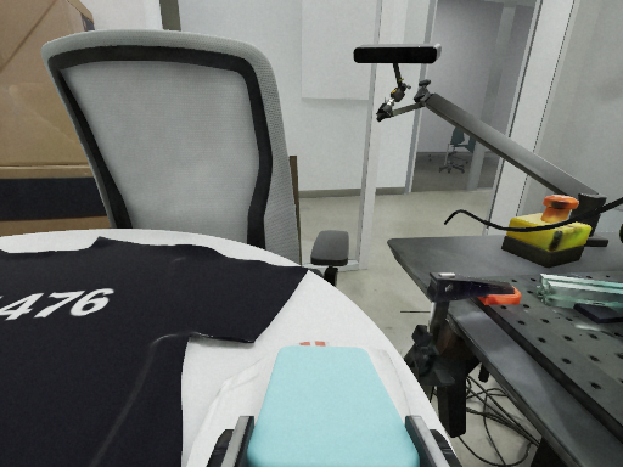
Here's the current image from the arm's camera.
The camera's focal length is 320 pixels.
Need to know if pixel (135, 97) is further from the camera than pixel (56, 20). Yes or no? No
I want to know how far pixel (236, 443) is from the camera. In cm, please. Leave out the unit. 12.7
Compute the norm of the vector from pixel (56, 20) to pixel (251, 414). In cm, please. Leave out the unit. 137.6
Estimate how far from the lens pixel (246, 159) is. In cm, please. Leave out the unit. 58.2
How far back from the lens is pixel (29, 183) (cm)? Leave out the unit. 112.4
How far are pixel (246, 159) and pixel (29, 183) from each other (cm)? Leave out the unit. 102.5
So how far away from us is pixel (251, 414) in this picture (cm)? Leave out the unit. 23.4
